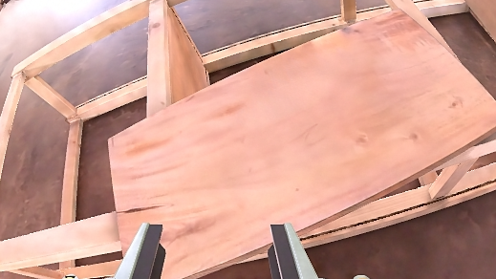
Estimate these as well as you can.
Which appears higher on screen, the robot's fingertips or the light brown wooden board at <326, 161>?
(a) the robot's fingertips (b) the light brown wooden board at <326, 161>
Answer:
(b)
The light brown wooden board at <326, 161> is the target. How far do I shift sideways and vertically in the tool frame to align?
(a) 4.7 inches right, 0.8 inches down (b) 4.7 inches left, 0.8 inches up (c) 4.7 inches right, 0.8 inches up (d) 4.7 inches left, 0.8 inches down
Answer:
(a)
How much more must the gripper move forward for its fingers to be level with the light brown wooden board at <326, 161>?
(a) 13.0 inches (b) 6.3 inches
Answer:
(b)
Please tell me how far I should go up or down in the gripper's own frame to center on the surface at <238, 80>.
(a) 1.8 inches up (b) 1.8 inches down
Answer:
(a)
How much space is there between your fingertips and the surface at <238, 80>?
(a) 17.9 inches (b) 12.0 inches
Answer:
(b)
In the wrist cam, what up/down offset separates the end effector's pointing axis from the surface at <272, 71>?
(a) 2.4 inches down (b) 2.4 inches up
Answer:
(b)
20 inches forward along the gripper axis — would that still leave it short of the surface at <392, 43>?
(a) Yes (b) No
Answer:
(b)
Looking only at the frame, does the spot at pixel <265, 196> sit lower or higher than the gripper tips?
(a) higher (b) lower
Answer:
(a)
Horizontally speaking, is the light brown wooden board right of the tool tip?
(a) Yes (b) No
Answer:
(a)
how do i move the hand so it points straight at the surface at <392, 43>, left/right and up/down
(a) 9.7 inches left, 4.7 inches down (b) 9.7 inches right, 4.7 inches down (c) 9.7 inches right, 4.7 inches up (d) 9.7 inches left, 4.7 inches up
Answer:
(c)
